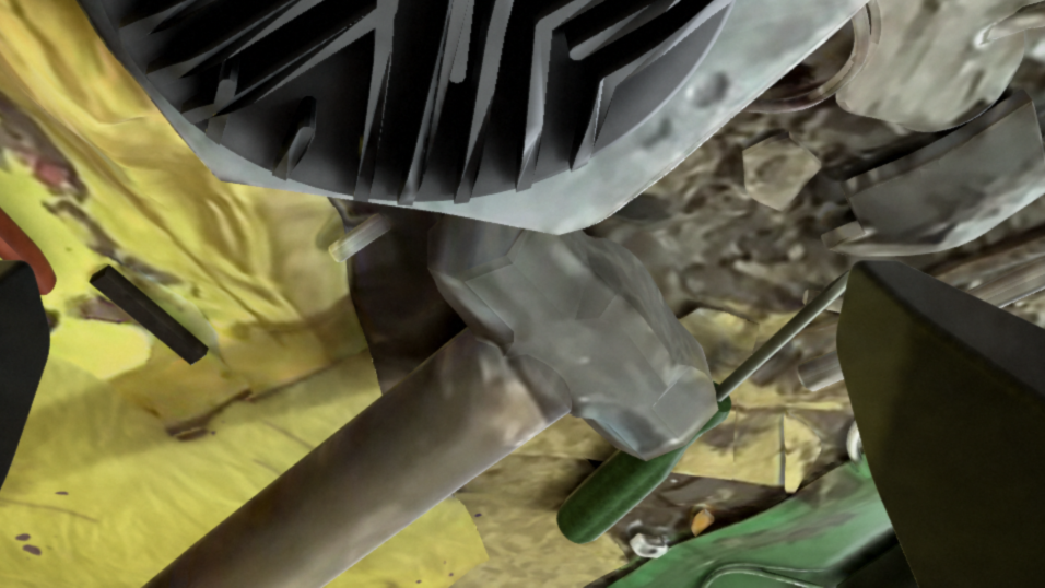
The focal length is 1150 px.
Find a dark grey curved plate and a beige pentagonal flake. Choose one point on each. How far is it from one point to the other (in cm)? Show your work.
Dark grey curved plate: pixel (924, 213), depth: about 34.1 cm
Beige pentagonal flake: pixel (766, 169), depth: about 34.4 cm
Difference in the image plane: about 4.8 cm
Depth difference = 34.4 - 34.1 = 0.3 cm
Total distance = sqrt(difference in the image plane^2 + depth difference^2) = sqrt(4.8^2 + 0.3^2) = 4.8 cm
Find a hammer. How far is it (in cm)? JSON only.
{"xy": [496, 388], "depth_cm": 34.8}
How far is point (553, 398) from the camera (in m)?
0.352
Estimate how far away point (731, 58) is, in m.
0.258
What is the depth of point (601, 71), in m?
0.222
